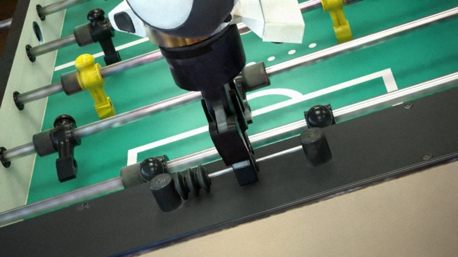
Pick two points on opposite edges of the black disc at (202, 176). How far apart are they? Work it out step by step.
Actual span ≈ 3.1 cm
Edge pixels: (199, 164), (208, 193)
Span in the image = √((208 - 199)² + (193 - 164)²) = 30 px
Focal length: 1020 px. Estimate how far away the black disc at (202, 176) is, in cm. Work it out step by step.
Distance = focal length · actual span / span in the image = 1020 · 3.1 / 30 = 105.4 cm
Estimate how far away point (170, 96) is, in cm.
152.8
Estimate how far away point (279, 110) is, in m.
1.394
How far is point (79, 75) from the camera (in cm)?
148.2
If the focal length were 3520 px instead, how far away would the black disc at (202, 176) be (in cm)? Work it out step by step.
Distance = focal length · actual span / span in the image = 3520 · 3.1 / 30 = 363.7 cm
